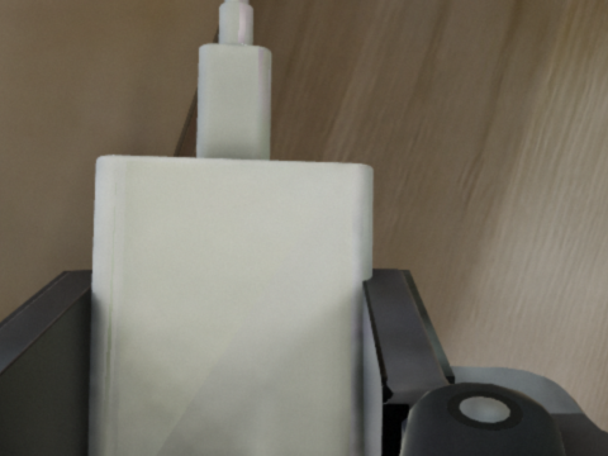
- Checking: how far is the surface at column 98, row 416 from my camera right now? A rough figure will do.
- 8 centimetres
- What depth would a depth sensor at the camera report for the surface at column 343, row 51? A rough figure will do.
- 30 centimetres
- At what distance from the camera does the surface at column 31, row 205 appear? A rough figure will do.
- 17 centimetres
- Is the surface at column 257, row 129 farther from the camera than the surface at column 595, row 316? (yes/no)
- no
